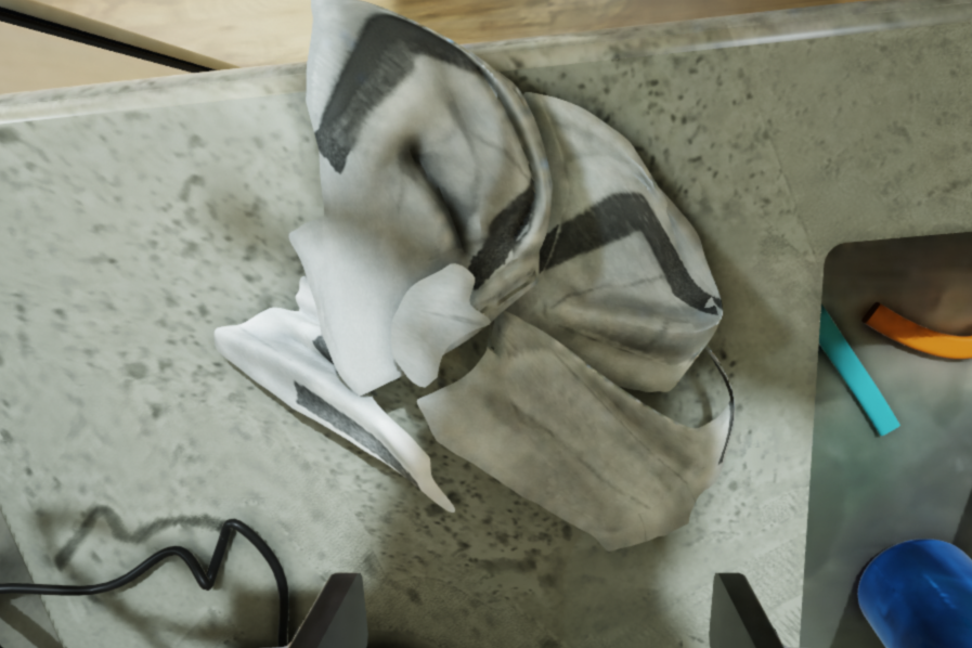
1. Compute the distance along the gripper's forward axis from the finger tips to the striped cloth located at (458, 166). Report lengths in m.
~0.106 meters.
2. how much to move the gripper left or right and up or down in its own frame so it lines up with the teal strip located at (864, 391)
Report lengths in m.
0.232 meters to the right, 0.022 meters down.
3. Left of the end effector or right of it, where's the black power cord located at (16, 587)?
Left.
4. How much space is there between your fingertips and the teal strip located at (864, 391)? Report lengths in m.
~0.377 meters.
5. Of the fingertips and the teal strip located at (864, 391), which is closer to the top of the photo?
The teal strip located at (864, 391).
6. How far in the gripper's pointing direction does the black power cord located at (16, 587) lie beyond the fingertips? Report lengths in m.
~0.133 meters.
